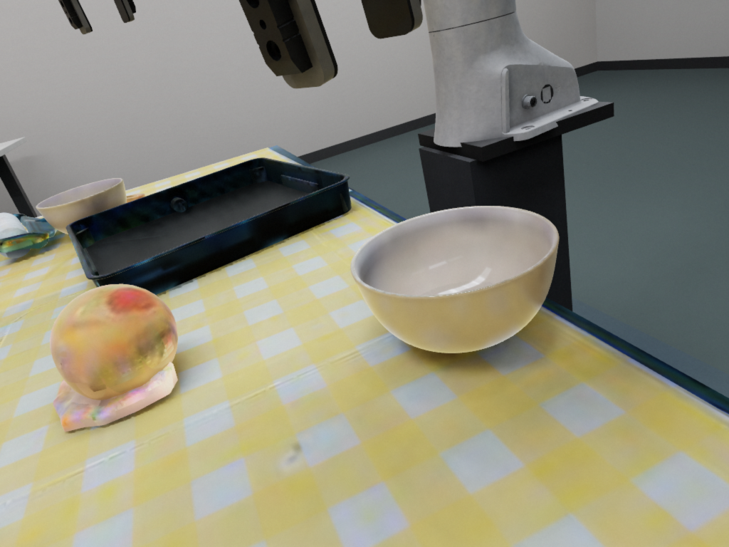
- From where this photo was taken, how far away is the black tray near (x=180, y=248), in inches?
- ~19.0 inches
- The bowl near (x=410, y=270) is how far from the camera, in inches?
- ~13.9 inches
- What is the distance between the camera and the point at (x=371, y=543), in inches?
- ~8.1 inches
- What's the straight distance from the bowl near (x=410, y=270) over to the black tray near (x=180, y=248), in inches?
- ~9.5 inches
- Find how much deeper the point at (x=218, y=396) is than the point at (x=300, y=24) in this image. Report lengths in inches.
- ~6.3 inches
- Which is further off, the point at (x=608, y=415) or the point at (x=504, y=356)?
- the point at (x=504, y=356)
- Compare the depth of the point at (x=255, y=491) and the point at (x=198, y=196). Which is farther?
- the point at (x=198, y=196)
